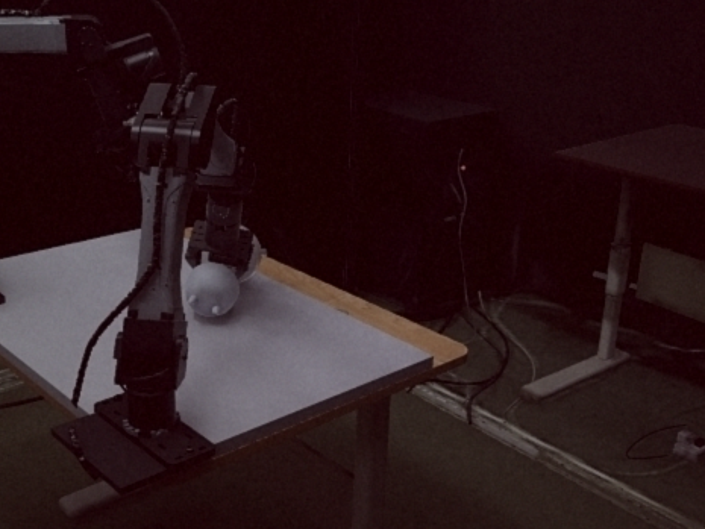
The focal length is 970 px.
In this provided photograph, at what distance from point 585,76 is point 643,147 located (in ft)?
1.940

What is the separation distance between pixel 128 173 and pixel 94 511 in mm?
794

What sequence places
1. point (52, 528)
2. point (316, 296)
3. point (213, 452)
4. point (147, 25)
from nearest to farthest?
1. point (213, 452)
2. point (316, 296)
3. point (52, 528)
4. point (147, 25)

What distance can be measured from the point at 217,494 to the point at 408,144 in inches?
50.41

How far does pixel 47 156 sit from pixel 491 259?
4.987 ft

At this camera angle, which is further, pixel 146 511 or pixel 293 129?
pixel 293 129

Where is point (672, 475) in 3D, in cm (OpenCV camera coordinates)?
(74.5, 49.1, 227.4)

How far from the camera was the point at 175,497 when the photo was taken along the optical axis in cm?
211.8

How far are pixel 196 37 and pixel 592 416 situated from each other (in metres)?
1.531

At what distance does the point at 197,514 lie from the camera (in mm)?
2064

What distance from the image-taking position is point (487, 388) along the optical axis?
2.644m

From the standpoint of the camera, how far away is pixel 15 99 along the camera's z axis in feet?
8.475

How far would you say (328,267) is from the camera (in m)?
3.234

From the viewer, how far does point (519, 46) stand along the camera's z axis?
10.164 feet

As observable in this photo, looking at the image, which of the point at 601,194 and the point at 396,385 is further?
the point at 601,194

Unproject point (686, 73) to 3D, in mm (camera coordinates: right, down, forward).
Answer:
(977, -559, 2858)

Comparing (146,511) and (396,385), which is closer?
(396,385)

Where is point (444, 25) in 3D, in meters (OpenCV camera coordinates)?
(0.306, -0.794, 3.226)

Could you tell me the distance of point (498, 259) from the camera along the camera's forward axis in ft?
11.037

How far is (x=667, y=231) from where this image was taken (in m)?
3.019

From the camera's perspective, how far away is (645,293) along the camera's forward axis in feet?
8.920

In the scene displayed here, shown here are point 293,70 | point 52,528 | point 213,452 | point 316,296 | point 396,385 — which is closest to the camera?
point 213,452

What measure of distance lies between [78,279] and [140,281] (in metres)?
0.592
